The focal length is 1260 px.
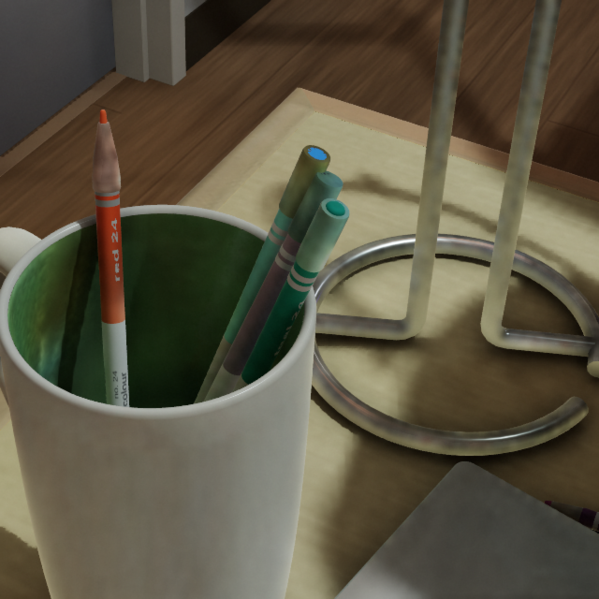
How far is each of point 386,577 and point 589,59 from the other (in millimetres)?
1967

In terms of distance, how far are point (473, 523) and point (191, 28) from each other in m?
1.786

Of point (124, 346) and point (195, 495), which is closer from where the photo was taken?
point (195, 495)

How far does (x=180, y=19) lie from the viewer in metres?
2.069

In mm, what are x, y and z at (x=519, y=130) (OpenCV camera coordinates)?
(82, -63, 470)

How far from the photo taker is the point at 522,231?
609mm

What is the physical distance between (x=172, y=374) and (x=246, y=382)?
0.191 feet

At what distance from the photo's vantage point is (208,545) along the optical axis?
1.109ft

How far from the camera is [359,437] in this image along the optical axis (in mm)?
503

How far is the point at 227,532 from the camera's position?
338mm

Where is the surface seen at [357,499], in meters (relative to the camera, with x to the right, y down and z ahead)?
(0.022, 0.076, 0.479)

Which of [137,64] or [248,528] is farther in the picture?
[137,64]

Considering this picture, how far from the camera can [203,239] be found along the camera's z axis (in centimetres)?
36.7

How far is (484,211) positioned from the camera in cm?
62.0

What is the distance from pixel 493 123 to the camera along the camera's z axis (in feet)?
6.846

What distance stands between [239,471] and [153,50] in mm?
1851

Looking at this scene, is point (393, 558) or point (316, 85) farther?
point (316, 85)
